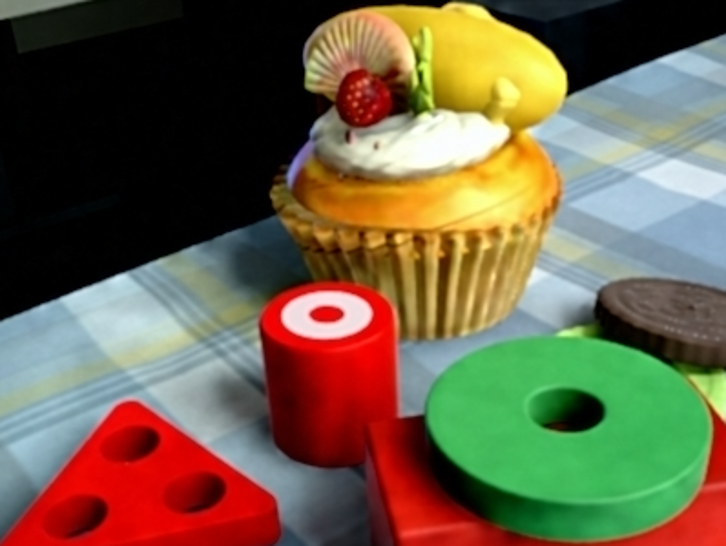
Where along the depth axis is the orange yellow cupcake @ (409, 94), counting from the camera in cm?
22.0 cm.

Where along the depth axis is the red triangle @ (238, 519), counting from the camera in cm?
17.1 cm.

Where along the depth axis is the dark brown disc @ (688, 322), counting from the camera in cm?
21.7 cm.

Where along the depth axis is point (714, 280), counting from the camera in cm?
25.9 cm.

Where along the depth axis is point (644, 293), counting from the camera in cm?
23.4 cm.

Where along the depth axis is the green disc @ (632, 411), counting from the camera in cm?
14.9 cm.

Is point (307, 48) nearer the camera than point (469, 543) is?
No.

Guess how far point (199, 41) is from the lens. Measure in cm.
90.9 cm.

